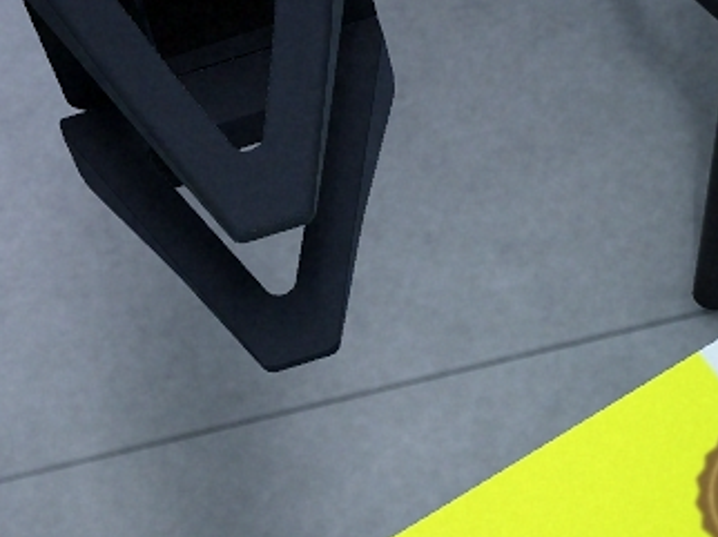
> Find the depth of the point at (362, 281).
1.38 meters
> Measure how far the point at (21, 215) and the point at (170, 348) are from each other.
0.13 meters
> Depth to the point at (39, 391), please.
1.37 meters
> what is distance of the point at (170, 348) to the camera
1.37 meters
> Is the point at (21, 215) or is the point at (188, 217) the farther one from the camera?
the point at (21, 215)
